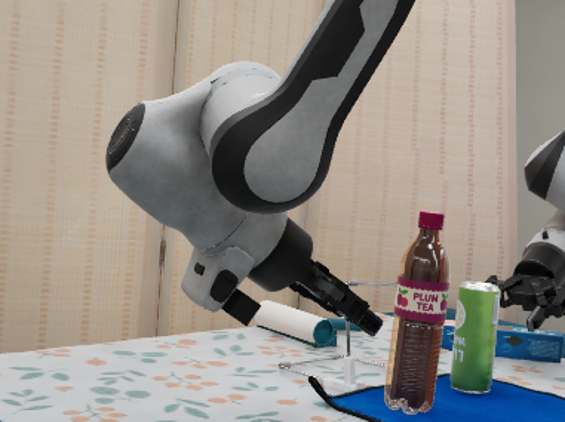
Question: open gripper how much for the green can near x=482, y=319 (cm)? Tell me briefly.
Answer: Just about 5.7cm.

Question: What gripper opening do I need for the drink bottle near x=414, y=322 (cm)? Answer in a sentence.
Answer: My estimate is 5.8cm.

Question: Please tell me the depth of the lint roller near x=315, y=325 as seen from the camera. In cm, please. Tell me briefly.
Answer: About 135.6cm.

